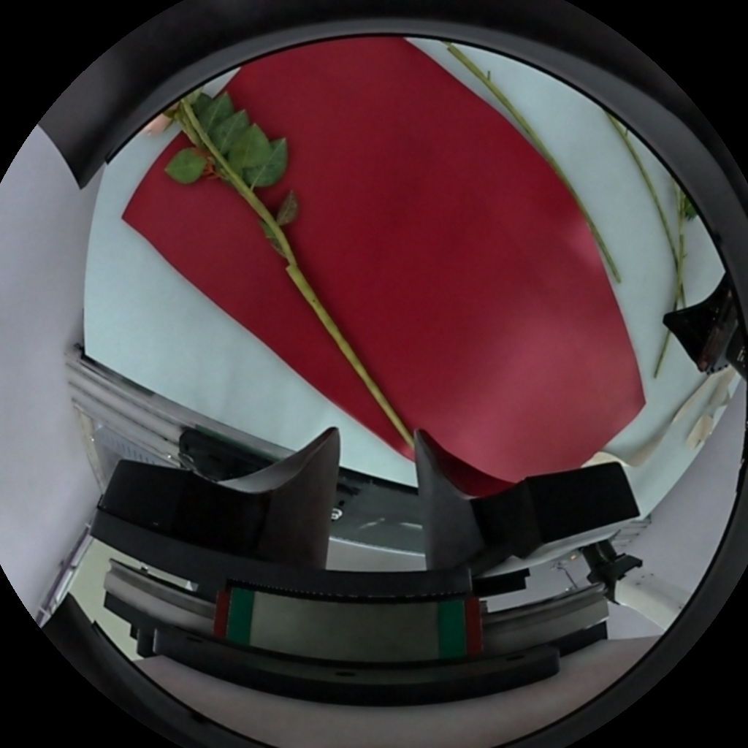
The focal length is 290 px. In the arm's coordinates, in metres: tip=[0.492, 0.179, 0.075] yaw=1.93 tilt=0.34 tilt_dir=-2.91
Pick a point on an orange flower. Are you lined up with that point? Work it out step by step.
Orange flower: pixel (239, 160)
Where the gripper would land: (372, 355)
Error right in the picture ≈ -0.082 m
Error up in the picture ≈ 0.156 m
Picture right, in the arm's axes = (cos(yaw), sin(yaw)) = (cos(1.93), sin(1.93)) = (-0.352, 0.936)
Picture up, in the arm's axes = (-sin(yaw), cos(yaw)) = (-0.936, -0.352)
Move = error right × picture right + error up × picture up = -0.082 × (-0.352, 0.936) + 0.156 × (-0.936, -0.352) = (-0.117, -0.132) m
Target = tip + move = (0.492, 0.179) + (-0.117, -0.132) = (0.375, 0.047) m
Distance to move = √((-0.117)² + (-0.132)²) = 0.176 m
Lined up (within 0.02 m)? 0.176 ≥ 0.02, so no
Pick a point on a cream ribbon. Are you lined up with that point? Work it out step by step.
Cream ribbon: pixel (639, 455)
Where the gripper would land: (372, 355)
Error right in the picture ≈ 0.402 m
Error up in the picture ≈ -0.170 m
Picture right, in the arm's axes = (cos(yaw), sin(yaw)) = (cos(1.93), sin(1.93)) = (-0.352, 0.936)
Picture up, in the arm's axes = (-sin(yaw), cos(yaw)) = (-0.936, -0.352)
Move = error right × picture right + error up × picture up = 0.402 × (-0.352, 0.936) + (-0.170) × (-0.936, -0.352) = (0.018, 0.436) m
Target = tip + move = (0.492, 0.179) + (0.018, 0.436) = (0.510, 0.615) m
Distance to move = √(0.018² + 0.436²) = 0.436 m
Lined up (within 0.02 m)? 0.436 ≥ 0.02, so no
